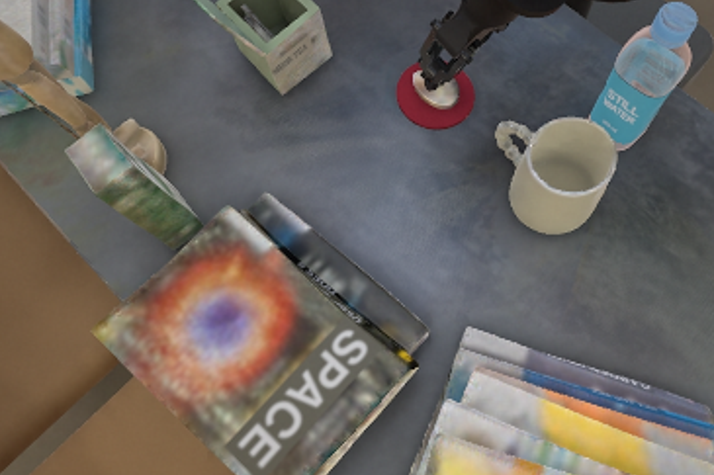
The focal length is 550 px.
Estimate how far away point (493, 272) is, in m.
0.549
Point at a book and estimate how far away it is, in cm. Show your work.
Position in the image: (218, 317)
Edges: (162, 268), (353, 443)
Span in the image = sqrt((353 - 162)^2 + (443 - 268)^2) = 259 px
True span ≈ 23.6 cm
Depth = focal length * true span / span in the image = 550 * 23.6 / 259 = 50.1 cm
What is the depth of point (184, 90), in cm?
61.1
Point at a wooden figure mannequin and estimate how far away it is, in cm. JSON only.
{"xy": [2, 43], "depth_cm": 38.7}
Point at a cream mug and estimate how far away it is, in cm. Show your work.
Position in the image: (562, 145)
Edges: (554, 119), (562, 232)
Span in the image = sqrt((562 - 554)^2 + (232 - 119)^2) = 113 px
True span ≈ 10.9 cm
Depth = focal length * true span / span in the image = 550 * 10.9 / 113 = 53.1 cm
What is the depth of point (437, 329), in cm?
53.2
